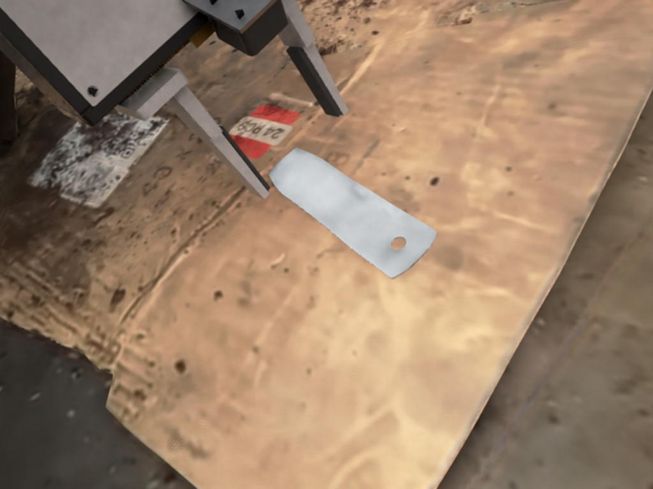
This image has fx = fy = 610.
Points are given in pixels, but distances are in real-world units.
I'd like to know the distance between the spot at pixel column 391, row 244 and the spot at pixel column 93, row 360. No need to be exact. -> 18 cm
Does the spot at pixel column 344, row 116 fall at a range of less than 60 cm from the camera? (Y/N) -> Y
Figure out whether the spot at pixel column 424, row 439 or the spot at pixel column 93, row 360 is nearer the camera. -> the spot at pixel column 424, row 439
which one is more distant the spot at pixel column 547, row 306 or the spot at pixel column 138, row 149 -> the spot at pixel column 138, row 149
